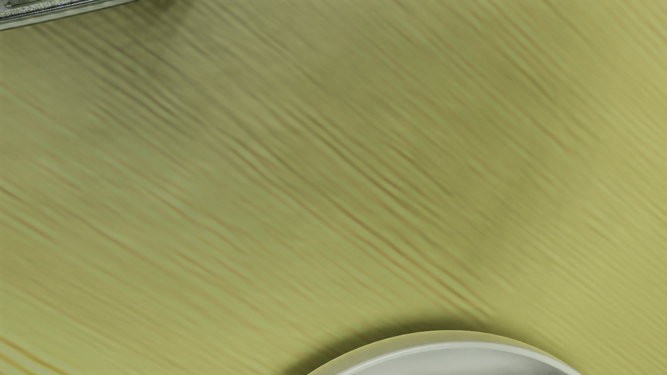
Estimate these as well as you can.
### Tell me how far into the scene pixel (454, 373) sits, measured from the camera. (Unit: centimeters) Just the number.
36.7

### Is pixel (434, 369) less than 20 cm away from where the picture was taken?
No.

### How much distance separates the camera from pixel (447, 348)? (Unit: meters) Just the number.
0.326

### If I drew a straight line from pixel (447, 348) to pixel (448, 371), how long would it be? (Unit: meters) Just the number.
0.044

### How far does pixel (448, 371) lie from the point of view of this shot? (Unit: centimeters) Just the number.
36.6

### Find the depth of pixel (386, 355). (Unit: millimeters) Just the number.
321

